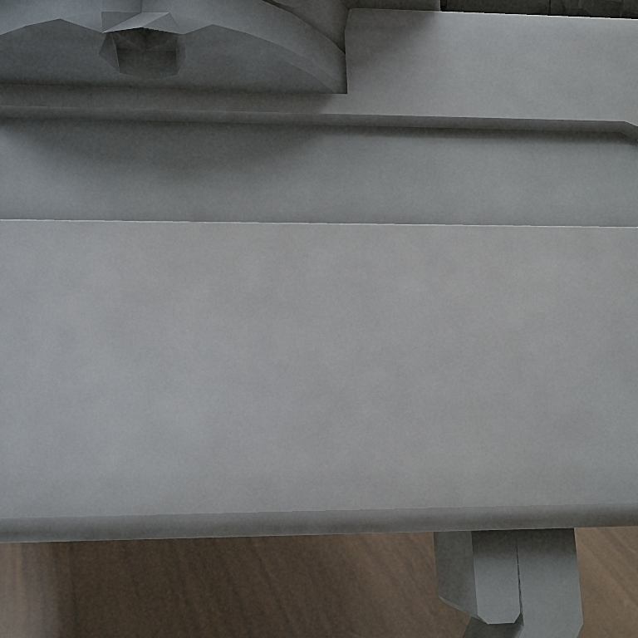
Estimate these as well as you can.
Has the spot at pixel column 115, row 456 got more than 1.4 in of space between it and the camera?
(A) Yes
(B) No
(A) Yes

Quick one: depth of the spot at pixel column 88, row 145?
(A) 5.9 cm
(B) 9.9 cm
(B) 9.9 cm

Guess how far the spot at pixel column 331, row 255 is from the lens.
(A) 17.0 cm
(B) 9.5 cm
(B) 9.5 cm

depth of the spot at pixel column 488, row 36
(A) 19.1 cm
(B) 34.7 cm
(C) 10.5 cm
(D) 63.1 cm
(C) 10.5 cm

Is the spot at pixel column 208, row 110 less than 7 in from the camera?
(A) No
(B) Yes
(B) Yes

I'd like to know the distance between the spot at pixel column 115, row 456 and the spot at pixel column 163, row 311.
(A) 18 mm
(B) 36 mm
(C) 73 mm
(A) 18 mm

